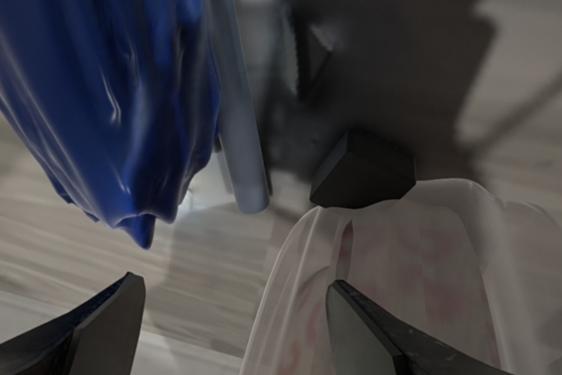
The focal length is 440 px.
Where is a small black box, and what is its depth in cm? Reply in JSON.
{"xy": [370, 166], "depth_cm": 24.6}
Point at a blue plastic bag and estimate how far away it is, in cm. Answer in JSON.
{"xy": [129, 59], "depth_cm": 14.4}
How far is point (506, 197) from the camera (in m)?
0.268
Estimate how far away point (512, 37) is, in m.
0.203
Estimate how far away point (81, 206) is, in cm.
19.3
